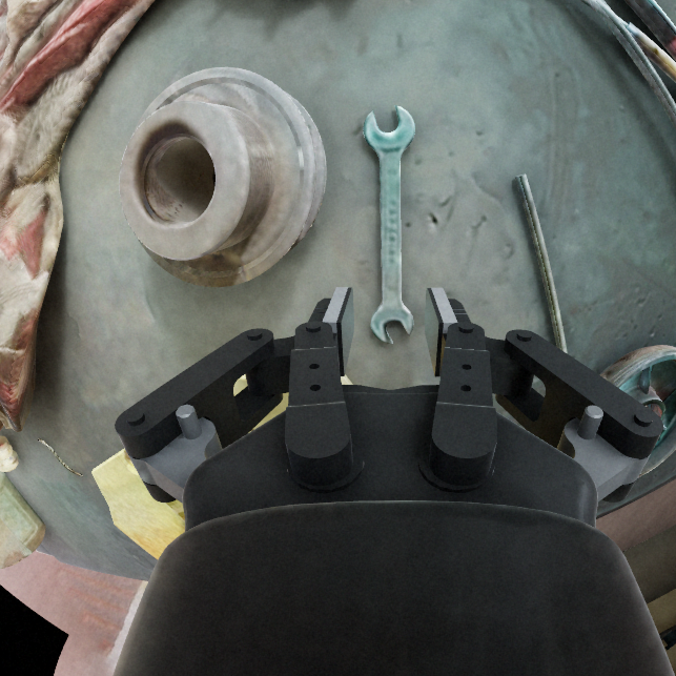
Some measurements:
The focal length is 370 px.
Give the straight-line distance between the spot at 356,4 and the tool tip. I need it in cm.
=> 15.1
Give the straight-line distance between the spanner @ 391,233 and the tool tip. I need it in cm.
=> 4.2
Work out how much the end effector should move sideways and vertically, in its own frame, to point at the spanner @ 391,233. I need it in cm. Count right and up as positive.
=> 0.1, 2.7
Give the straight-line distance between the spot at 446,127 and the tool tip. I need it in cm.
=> 9.2
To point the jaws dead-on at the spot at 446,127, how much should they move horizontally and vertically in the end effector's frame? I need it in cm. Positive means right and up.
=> 2.7, 7.9
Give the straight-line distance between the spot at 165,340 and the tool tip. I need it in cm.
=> 14.6
